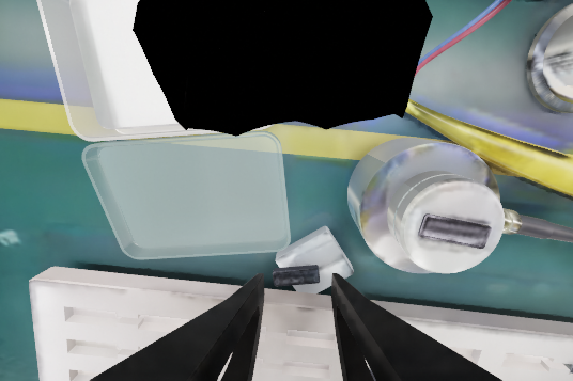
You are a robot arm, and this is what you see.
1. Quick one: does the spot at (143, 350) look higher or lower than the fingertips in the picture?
lower
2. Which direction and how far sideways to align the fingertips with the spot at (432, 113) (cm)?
right 6 cm
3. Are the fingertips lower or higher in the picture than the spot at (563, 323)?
higher
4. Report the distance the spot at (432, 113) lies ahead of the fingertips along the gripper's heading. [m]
approximately 0.01 m
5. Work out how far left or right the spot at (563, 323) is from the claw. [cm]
right 15 cm
